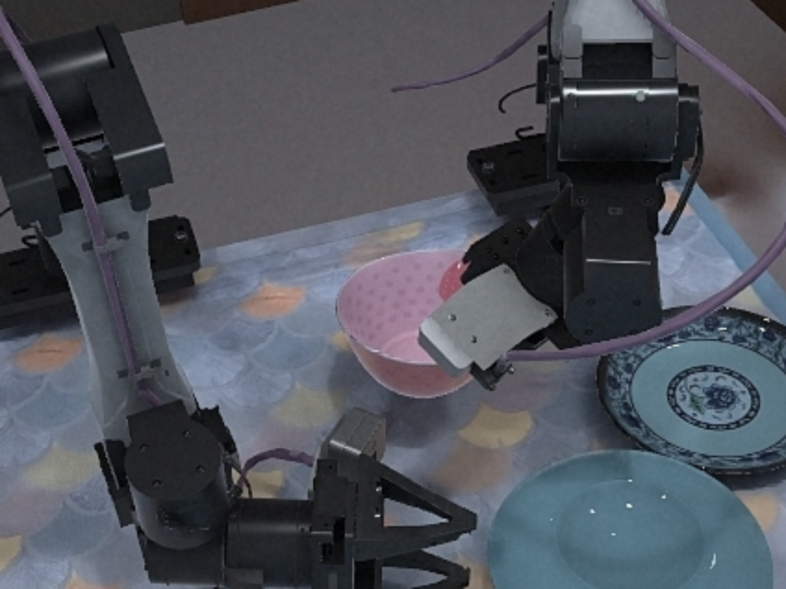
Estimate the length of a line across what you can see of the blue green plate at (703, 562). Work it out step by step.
Real span ≈ 17.8 cm
Edges: (487, 564), (772, 564)
Span in pixels = 772 - 487 = 285 px
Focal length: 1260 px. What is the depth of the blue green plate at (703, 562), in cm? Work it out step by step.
Depth = focal length · real span / span in pixels = 1260 · 17.8 / 285 = 78.7 cm
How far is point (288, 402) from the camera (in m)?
1.01
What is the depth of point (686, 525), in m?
0.81
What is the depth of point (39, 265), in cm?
109.7
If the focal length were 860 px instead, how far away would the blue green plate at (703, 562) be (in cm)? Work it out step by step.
Depth = focal length · real span / span in pixels = 860 · 17.8 / 285 = 53.7 cm
